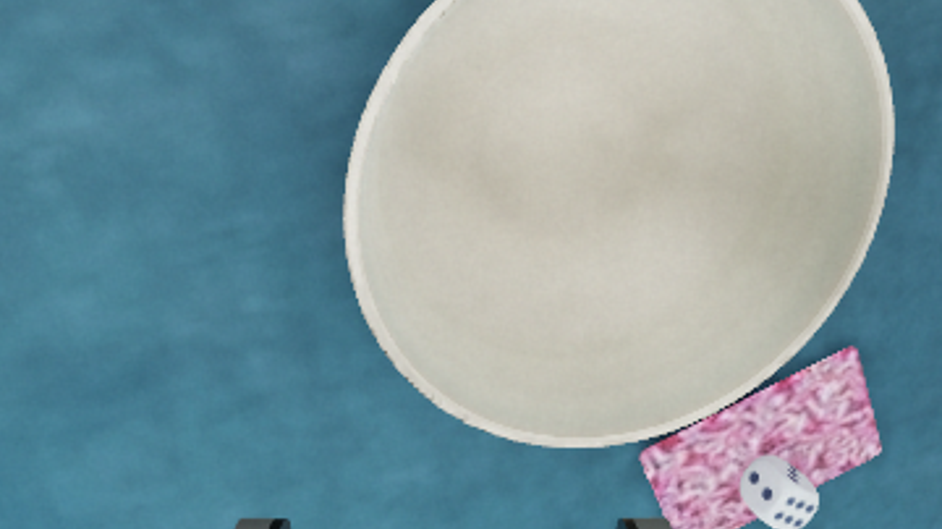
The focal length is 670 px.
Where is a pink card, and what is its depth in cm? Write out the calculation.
Pixel: (822, 443)
Endpoints: (659, 505), (868, 398)
Size in pixels = sqrt((868 - 659)^2 + (505 - 398)^2) = 235 px
Actual size ≈ 8.4 cm
Distance = focal length * actual size / size in pixels = 670 * 8.4 / 235 = 23.9 cm
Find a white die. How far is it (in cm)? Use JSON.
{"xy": [778, 504], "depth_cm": 22.4}
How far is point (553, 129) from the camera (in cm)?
18.1
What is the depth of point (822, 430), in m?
0.24
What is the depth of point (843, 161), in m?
0.15
